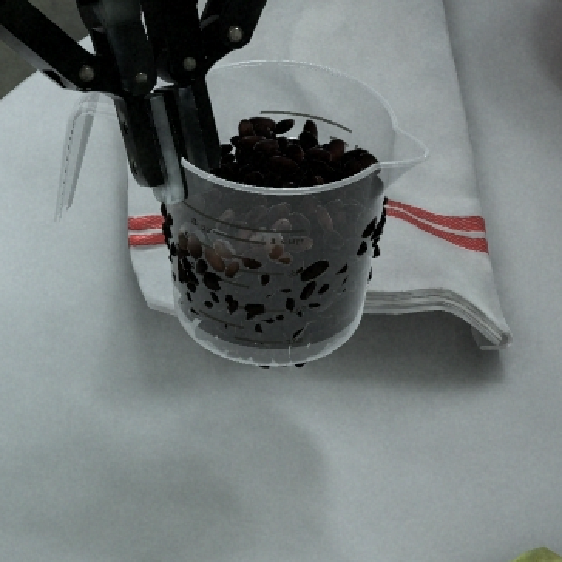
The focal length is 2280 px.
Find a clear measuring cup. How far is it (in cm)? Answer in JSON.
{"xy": [236, 221], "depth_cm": 76.7}
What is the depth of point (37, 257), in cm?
96.6
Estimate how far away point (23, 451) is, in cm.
87.0
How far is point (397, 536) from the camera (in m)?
0.824
